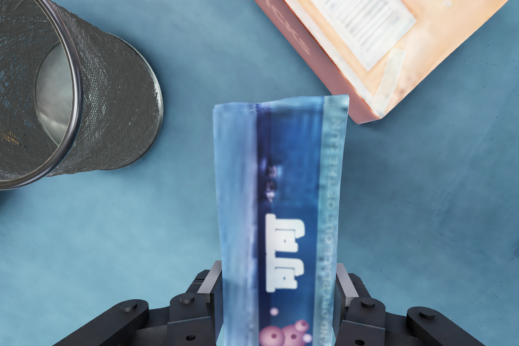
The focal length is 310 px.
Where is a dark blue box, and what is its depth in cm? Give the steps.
Pixel: (281, 309)
Edge pixels: (219, 230), (337, 225)
Size in pixels = √((337 - 219)² + (230 - 225)²) = 118 px
Actual size ≈ 4.8 cm
Distance from the camera = focal length × actual size / size in pixels = 310 × 4.8 / 118 = 12.6 cm
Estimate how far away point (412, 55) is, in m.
0.143
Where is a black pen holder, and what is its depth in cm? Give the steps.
Pixel: (106, 114)
Edge pixels: (76, 14), (76, 172)
Size in pixels = 172 - 14 = 158 px
Actual size ≈ 7.2 cm
Distance from the camera = focal length × actual size / size in pixels = 310 × 7.2 / 158 = 14.1 cm
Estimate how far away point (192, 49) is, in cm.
19.3
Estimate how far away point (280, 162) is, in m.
0.119
